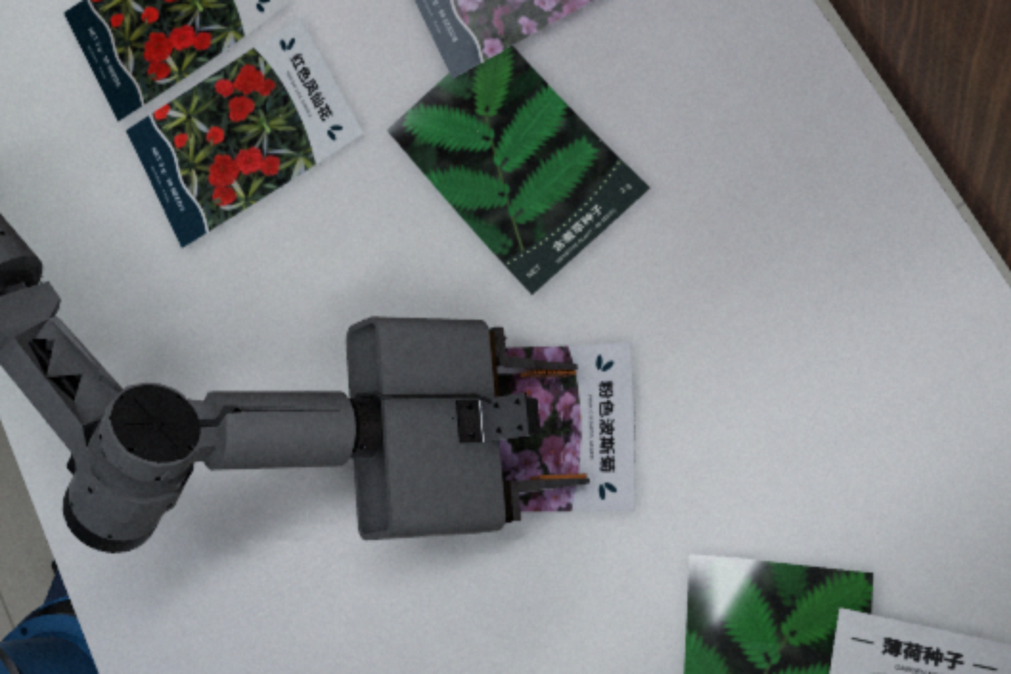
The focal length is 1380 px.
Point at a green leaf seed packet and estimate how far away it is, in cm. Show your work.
Position in the image: (531, 161)
Edges: (458, 214), (572, 109)
Size in the image = √((572 - 458)² + (214 - 109)²) = 155 px
Real size ≈ 11.3 cm
Distance from the camera = focal length · real size / size in the image = 1380 · 11.3 / 155 = 100.6 cm
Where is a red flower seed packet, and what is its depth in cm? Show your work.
Position in the image: (282, 100)
Edges: (155, 189), (332, 74)
Size in the image = √((332 - 155)² + (189 - 74)²) = 211 px
Real size ≈ 16.9 cm
Distance from the camera = focal length · real size / size in the image = 1380 · 16.9 / 211 = 110.5 cm
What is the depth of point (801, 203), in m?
0.951
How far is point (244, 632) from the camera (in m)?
1.006
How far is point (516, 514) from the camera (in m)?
0.889
